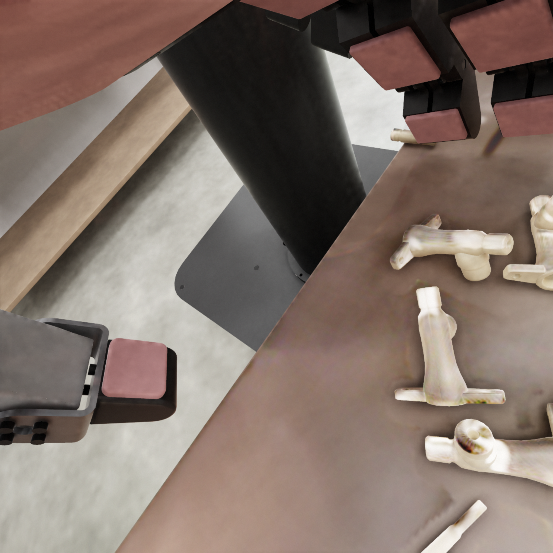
### How far is the surface at (494,71) from me, looking through this camera in mm?
131 millimeters

### Give me the range from the camera to the pipe fitting near (465,450). Measure in mm.
102 millimeters

### The off-white metal fitting near (446,377) nearer to the lens than the surface at (332,421)?
Yes

### Which is nearer to us in this shot, the surface at (257,497) or the surface at (140,470)?
The surface at (257,497)

